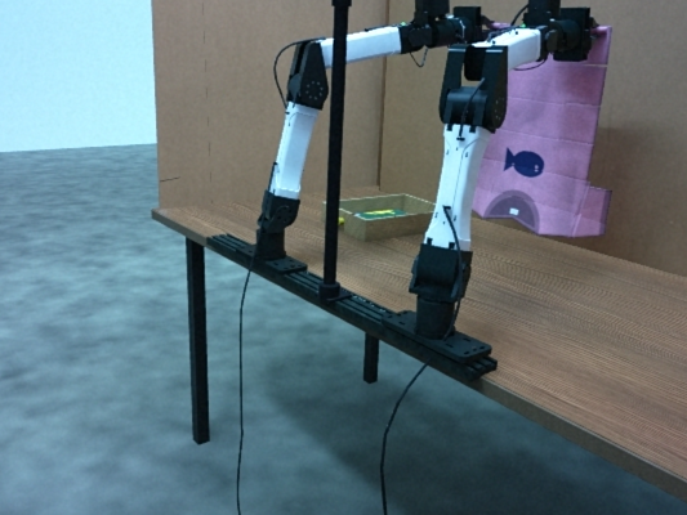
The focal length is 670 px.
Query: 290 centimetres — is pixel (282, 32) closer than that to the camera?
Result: Yep.
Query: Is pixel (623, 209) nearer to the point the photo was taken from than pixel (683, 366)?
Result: Nope.
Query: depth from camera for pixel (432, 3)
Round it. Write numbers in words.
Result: One hundred forty-three centimetres.
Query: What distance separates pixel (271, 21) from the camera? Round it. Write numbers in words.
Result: Two hundred centimetres.
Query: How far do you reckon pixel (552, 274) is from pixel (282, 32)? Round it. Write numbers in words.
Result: One hundred ten centimetres.
